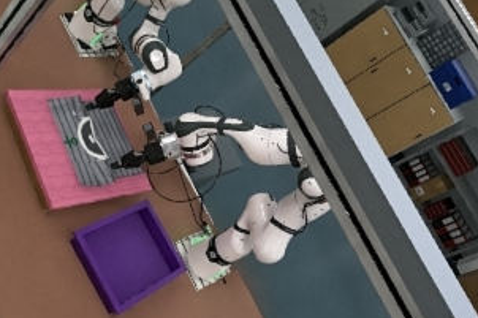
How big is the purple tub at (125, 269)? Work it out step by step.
True size ≈ 29.1 cm
Opposite edges: (107, 217), (149, 294)
Apparent size = √((149 - 107)² + (294 - 217)²) = 88 px
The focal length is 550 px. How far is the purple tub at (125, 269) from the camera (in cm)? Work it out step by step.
Distance = focal length × true size / apparent size = 550 × 29.1 / 88 = 181.9 cm
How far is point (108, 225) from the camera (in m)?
1.922
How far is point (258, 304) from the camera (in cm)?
342.4
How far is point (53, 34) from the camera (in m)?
2.183
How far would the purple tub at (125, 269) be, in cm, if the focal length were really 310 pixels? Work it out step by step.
Distance = focal length × true size / apparent size = 310 × 29.1 / 88 = 102.5 cm
